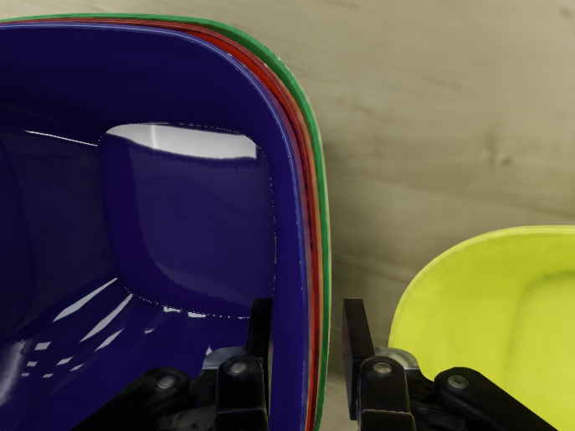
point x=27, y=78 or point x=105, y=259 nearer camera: point x=27, y=78
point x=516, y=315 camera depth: 9.8 in
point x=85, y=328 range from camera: 12.0 in
